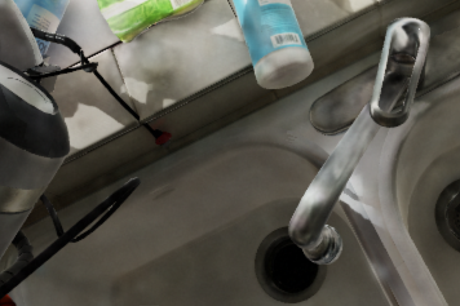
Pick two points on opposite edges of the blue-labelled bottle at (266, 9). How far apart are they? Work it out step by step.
Actual size ~ 6.0 cm
Edges: (239, 19), (290, 1)
Size in the image = sqrt((290 - 239)**2 + (19 - 1)**2) = 54 px
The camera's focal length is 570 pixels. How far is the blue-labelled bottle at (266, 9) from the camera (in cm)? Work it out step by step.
Distance from the camera = focal length * actual size / size in the image = 570 * 6.0 / 54 = 63.3 cm
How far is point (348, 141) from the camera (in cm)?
54.3
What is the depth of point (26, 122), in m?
0.372
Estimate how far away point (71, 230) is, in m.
0.296
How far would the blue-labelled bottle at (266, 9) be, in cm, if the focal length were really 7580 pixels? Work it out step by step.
Distance from the camera = focal length * actual size / size in the image = 7580 * 6.0 / 54 = 842.2 cm
